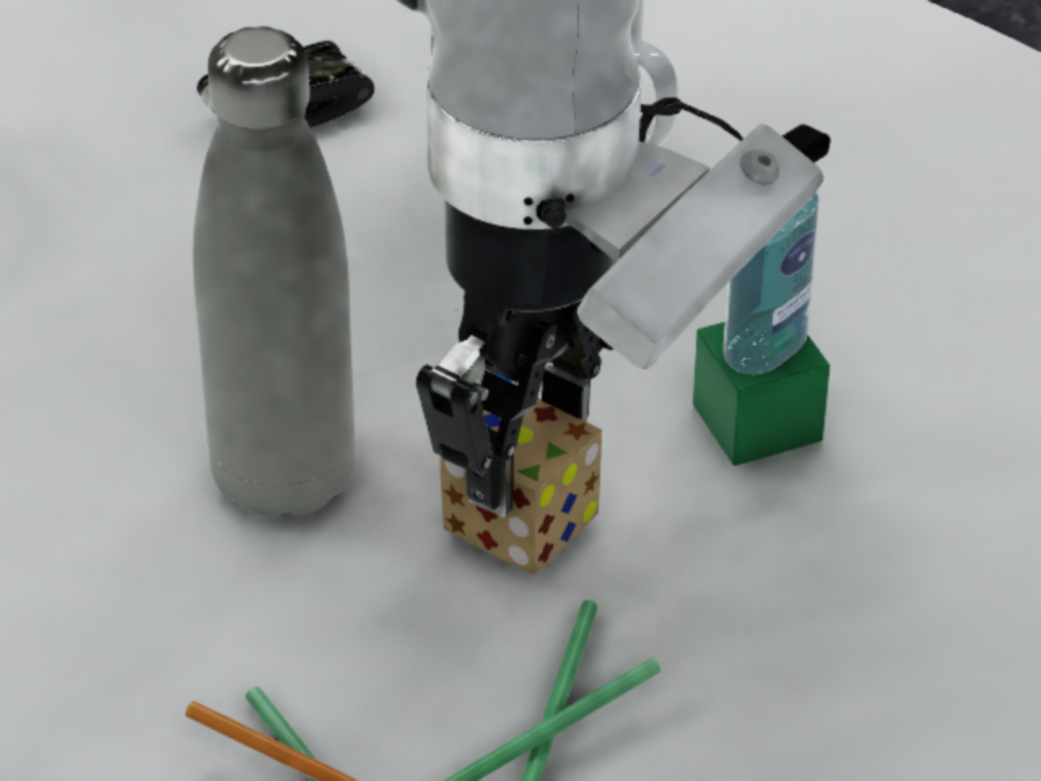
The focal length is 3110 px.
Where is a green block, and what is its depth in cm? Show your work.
Pixel: (758, 428)
Opposite edges: (693, 391), (827, 399)
Size in the image = √((827 − 693)² + (399 − 391)²) = 134 px
Physical size ≈ 6.9 cm
Depth = focal length × physical size / size in the image = 3110 × 6.9 / 134 = 160.1 cm
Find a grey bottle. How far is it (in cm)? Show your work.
Pixel: (296, 352)
Opposite edges: (196, 320), (349, 308)
Size in the image = √((349 − 196)² + (320 − 308)²) = 153 px
Physical size ≈ 6.9 cm
Depth = focal length × physical size / size in the image = 3110 × 6.9 / 153 = 140.3 cm
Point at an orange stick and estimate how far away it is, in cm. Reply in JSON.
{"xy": [303, 763], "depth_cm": 132.7}
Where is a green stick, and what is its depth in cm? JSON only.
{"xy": [599, 700], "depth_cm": 136.3}
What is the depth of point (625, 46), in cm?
126.4
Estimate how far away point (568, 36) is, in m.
1.227
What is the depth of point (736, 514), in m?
1.477
